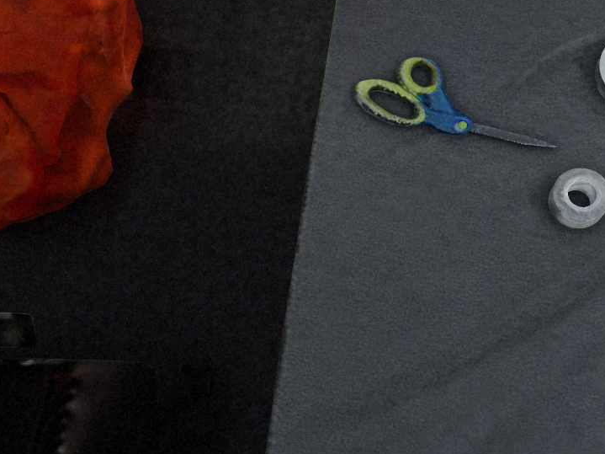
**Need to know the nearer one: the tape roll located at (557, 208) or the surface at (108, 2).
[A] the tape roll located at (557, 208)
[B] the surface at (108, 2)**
A

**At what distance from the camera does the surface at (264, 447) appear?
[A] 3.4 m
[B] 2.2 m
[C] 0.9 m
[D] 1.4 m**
D

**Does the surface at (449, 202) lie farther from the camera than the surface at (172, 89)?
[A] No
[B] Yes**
A

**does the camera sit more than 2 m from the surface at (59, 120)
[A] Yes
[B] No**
B

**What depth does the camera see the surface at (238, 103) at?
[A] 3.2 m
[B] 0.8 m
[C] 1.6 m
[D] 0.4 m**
C

